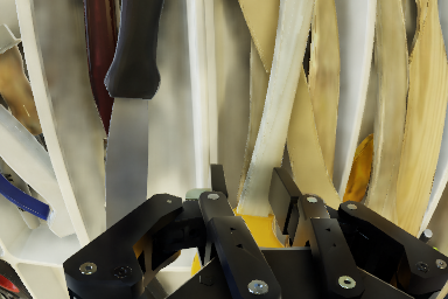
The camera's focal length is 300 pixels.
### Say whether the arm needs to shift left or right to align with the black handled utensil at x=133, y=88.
left

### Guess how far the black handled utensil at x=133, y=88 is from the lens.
16.9cm

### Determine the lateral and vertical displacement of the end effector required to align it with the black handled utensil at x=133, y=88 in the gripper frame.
left 6.4cm; up 5.1cm

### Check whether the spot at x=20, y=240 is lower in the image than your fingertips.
yes

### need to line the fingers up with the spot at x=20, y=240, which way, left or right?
left

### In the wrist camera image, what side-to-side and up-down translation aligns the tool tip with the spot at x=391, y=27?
right 8.8cm; up 9.5cm

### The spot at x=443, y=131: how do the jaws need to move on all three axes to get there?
right 15.7cm; up 3.1cm; forward 1.4cm

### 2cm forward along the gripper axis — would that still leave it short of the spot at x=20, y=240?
yes

